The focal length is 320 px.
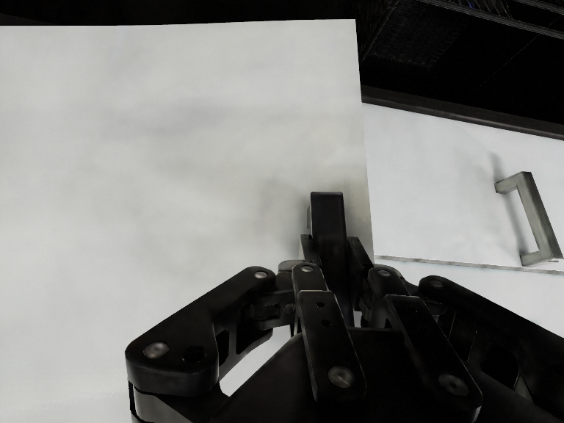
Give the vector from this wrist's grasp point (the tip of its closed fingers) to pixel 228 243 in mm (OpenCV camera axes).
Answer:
(-57, -4, 15)

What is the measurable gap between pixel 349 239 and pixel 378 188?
6.00 inches

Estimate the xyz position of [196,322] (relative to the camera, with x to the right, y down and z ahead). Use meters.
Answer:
(-0.025, 0.032, 0.092)

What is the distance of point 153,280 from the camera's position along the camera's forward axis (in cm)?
18.1

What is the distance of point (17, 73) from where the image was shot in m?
0.24

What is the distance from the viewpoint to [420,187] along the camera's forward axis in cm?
31.2

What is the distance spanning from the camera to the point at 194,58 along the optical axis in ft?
0.79

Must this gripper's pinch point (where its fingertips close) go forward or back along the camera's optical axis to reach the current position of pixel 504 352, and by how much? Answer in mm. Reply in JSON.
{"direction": "back", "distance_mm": 67}

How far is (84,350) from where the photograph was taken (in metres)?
0.17

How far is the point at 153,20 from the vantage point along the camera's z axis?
2.110ft

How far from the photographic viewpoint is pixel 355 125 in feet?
0.70

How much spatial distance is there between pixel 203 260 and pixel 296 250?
5.5 centimetres

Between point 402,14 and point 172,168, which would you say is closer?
point 172,168

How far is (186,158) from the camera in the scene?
20.9 centimetres

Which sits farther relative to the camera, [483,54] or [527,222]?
[483,54]

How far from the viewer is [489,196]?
328 mm

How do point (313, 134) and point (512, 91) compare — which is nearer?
point (313, 134)

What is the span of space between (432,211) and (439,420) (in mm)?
265

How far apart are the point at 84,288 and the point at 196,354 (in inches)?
5.23

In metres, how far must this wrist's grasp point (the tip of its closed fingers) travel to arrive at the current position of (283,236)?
0.03

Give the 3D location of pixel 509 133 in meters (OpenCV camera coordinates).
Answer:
(0.264, -0.091, 0.367)

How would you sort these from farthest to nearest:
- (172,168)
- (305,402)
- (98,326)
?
(172,168) > (98,326) > (305,402)

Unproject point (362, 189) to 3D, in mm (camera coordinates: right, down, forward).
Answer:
(50, -13, 197)

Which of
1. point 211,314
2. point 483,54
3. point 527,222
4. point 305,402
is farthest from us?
point 483,54

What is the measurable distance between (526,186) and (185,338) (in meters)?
0.34

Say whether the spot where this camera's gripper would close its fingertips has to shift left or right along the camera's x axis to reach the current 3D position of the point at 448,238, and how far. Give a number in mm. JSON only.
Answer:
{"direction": "right", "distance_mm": 132}

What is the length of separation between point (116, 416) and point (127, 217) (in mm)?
106
